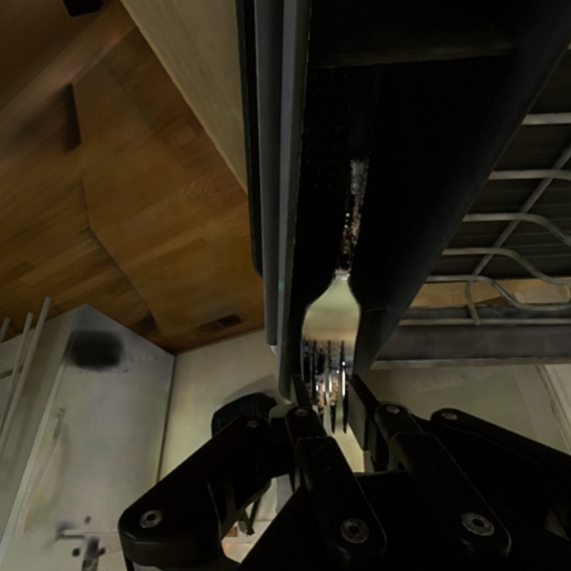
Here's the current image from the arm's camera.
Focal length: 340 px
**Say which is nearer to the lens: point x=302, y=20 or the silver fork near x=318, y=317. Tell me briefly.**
Point x=302, y=20 is the nearer one.

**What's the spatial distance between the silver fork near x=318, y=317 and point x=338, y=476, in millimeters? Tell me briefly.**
They're about 84 mm apart.

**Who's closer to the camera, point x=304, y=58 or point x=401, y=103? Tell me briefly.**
That's point x=304, y=58.

